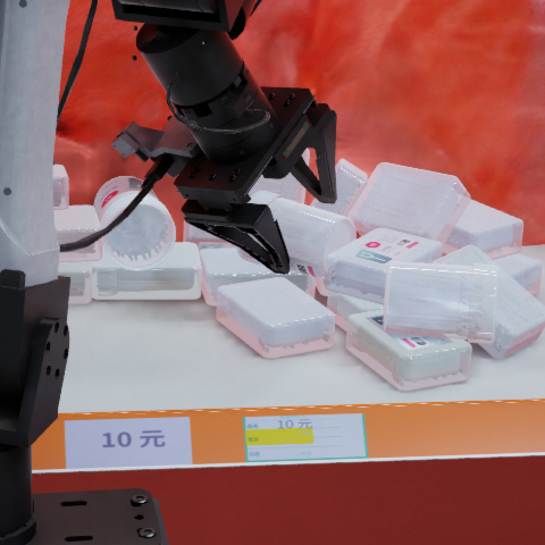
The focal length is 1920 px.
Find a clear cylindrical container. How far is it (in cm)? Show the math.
Location: (438, 309)
Opposite edges: (385, 296), (470, 302)
Size in pixels = √((470 - 385)² + (302 - 296)²) = 85 px
Actual size ≈ 5.7 cm
Depth = focal length × actual size / size in pixels = 1920 × 5.7 / 85 = 128.8 cm
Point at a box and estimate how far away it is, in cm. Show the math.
Location: (281, 320)
Opposite edges: (223, 325), (329, 309)
Size in pixels = √((329 - 223)² + (325 - 309)²) = 107 px
Actual size ≈ 7.8 cm
Depth = focal length × actual size / size in pixels = 1920 × 7.8 / 107 = 140.0 cm
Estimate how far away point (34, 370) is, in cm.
100.3
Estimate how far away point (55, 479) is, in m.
1.535
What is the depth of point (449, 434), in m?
1.225
